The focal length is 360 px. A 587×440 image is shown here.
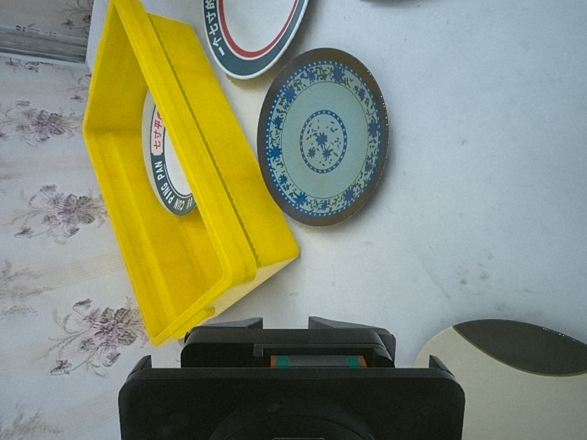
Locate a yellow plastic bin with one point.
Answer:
[218,174]

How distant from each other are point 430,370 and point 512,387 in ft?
0.599

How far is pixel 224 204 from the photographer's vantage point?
33.0cm

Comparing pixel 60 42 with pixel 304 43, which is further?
pixel 60 42

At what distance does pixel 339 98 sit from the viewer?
311 mm

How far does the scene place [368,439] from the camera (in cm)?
9.7

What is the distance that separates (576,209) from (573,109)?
0.056 m

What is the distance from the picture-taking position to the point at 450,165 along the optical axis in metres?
0.258

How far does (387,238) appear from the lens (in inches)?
11.90

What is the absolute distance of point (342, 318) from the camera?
0.350m

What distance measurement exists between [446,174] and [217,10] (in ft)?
1.049

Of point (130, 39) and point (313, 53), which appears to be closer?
point (313, 53)

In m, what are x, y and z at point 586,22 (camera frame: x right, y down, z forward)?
(0.155, -0.105, 0.199)

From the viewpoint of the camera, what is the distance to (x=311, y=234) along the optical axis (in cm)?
36.5

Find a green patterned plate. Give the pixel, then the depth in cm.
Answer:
(315, 152), 34.0 cm

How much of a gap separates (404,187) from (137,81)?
1.392 feet

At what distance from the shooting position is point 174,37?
1.409 feet

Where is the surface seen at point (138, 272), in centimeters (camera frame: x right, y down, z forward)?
(-21.7, 7.3, 48.9)

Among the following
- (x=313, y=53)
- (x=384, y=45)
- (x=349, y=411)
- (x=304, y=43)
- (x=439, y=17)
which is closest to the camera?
(x=349, y=411)
